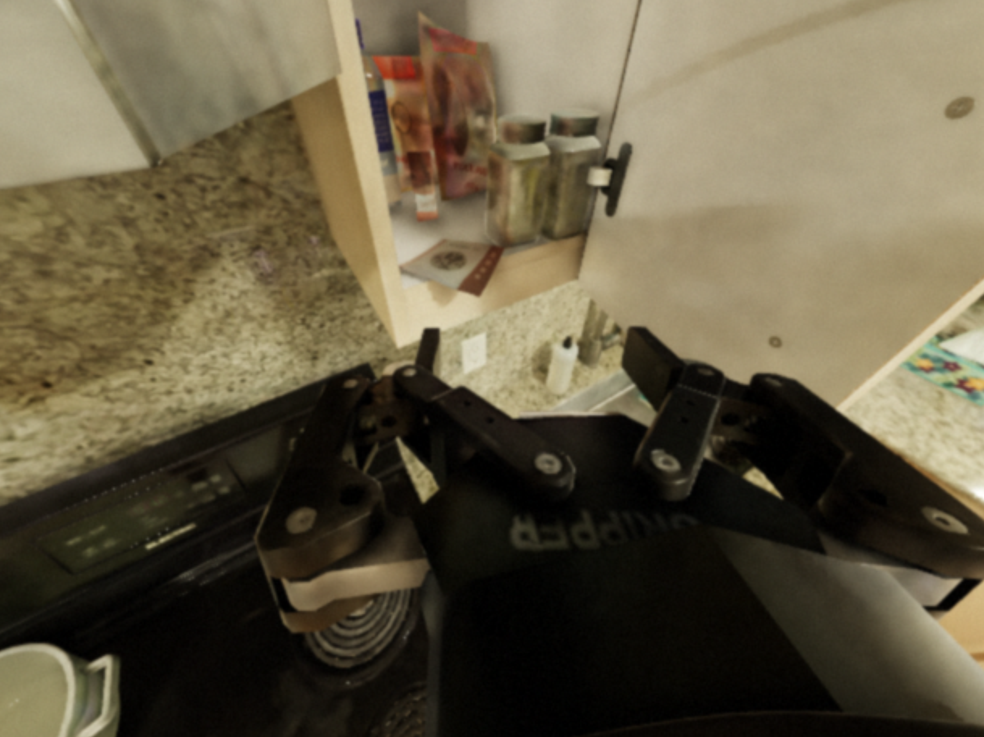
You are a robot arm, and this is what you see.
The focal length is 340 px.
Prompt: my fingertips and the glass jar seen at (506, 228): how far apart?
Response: 19.9 centimetres

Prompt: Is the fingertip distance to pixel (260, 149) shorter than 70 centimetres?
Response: yes

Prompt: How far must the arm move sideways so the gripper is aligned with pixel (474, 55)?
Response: 2.4 centimetres to the left

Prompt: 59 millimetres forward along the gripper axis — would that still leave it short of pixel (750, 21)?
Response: yes

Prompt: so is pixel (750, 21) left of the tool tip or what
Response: no

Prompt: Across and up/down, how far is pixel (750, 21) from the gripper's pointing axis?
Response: 13.1 centimetres to the right / 15.5 centimetres up

